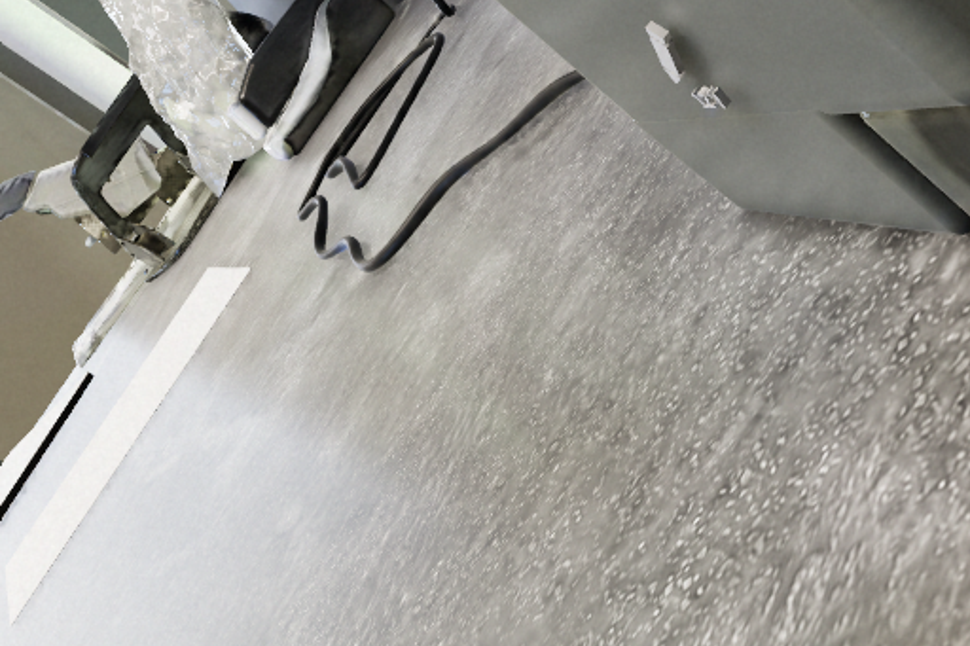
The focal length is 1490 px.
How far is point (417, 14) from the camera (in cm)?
110.4
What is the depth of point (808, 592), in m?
0.258
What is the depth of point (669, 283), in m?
0.392
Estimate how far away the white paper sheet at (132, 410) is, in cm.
106.5
